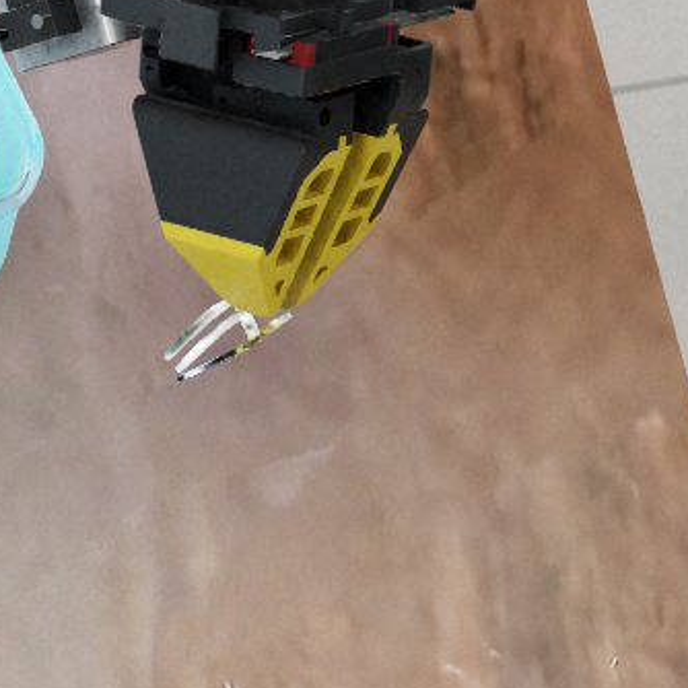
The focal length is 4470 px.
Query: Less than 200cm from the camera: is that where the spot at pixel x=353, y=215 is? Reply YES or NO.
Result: YES.
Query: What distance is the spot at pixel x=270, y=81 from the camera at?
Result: 123cm.
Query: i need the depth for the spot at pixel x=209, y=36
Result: 123cm.
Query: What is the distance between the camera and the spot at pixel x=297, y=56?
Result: 123cm.
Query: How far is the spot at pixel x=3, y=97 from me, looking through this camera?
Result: 141cm.
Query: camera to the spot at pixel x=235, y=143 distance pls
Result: 126cm.
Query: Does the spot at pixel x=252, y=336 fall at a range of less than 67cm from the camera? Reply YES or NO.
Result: NO.
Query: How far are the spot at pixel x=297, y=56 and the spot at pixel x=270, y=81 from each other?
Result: 1cm.
